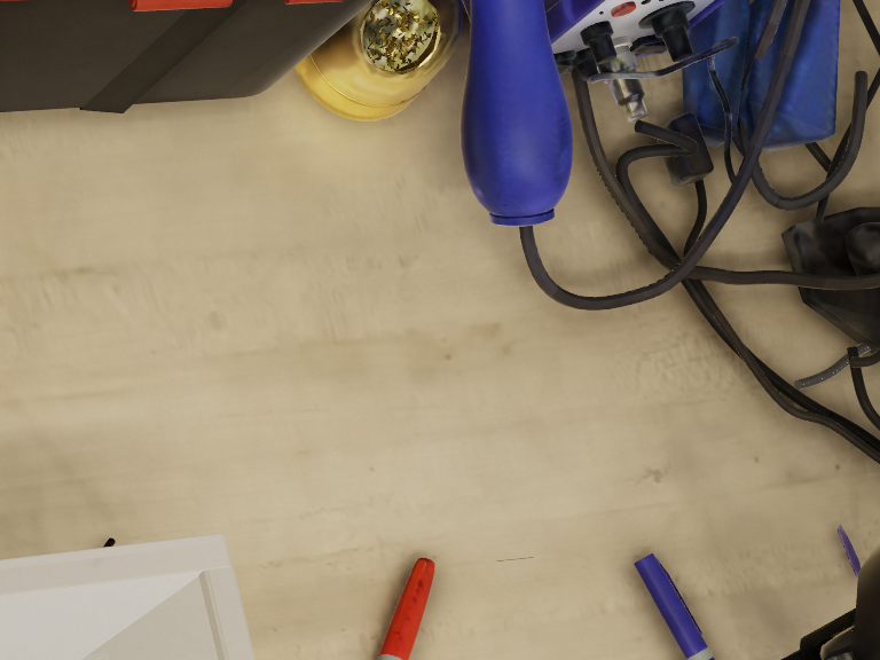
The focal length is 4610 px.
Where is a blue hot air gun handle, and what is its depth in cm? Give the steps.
Position in the image: (500, 158)
Opposite edges: (460, 113), (569, 113)
Span in the image = 569 - 460 = 109 px
Physical span ≈ 4.7 cm
Distance from the camera = focal length * physical span / span in the image = 4610 * 4.7 / 109 = 198.8 cm
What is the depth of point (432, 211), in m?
2.058
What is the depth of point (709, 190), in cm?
213.5
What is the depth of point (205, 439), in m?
1.964
